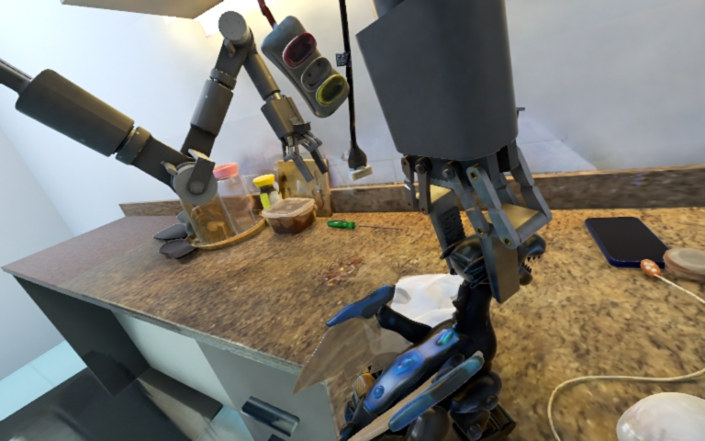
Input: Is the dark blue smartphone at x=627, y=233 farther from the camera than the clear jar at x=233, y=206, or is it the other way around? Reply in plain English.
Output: The farther one is the clear jar.
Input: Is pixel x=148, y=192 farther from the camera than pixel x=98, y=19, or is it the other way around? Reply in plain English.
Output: The farther one is pixel x=148, y=192.
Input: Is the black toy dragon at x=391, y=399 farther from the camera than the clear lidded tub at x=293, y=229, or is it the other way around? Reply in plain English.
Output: The farther one is the clear lidded tub.
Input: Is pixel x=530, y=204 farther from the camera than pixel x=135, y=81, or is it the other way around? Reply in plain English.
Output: The farther one is pixel x=135, y=81.
